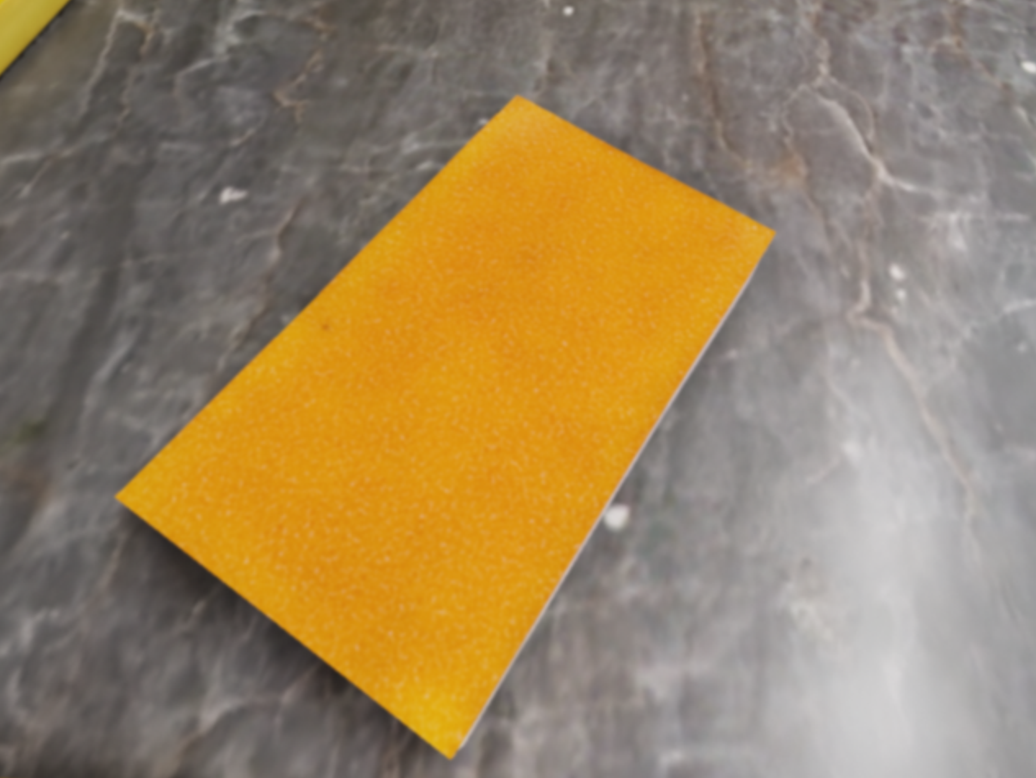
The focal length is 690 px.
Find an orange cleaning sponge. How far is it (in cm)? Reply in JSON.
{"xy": [380, 529], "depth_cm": 11.5}
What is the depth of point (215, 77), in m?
0.189
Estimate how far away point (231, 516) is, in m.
0.114
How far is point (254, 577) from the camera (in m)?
0.110
